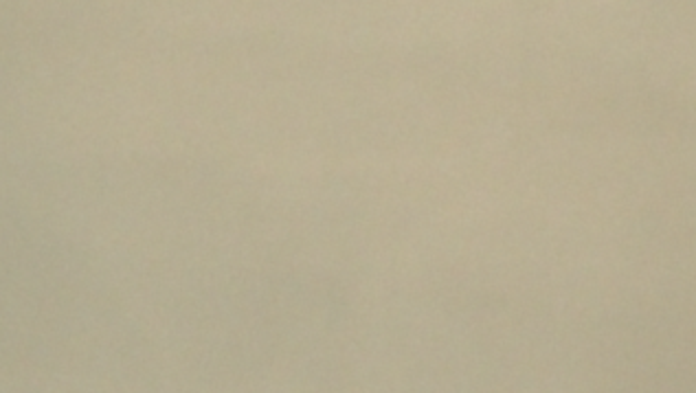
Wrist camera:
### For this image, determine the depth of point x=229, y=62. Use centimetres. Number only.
9.0

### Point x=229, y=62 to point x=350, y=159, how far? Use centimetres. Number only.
0.8

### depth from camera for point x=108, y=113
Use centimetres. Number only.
8.8

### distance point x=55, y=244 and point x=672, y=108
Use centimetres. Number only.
3.0

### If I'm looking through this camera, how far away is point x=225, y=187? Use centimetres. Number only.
8.6

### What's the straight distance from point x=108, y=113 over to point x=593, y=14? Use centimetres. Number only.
2.5

